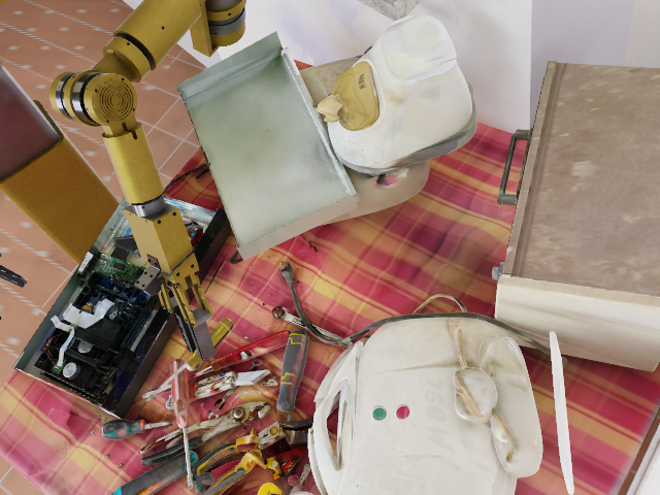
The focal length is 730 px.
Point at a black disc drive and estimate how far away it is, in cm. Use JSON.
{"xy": [108, 337], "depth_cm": 115.0}
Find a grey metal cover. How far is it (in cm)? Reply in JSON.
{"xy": [261, 109], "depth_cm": 123.0}
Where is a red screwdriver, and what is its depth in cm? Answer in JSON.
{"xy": [249, 353], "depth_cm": 111.2}
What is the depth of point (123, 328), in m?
1.158
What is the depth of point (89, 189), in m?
1.531
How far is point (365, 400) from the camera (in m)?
0.931
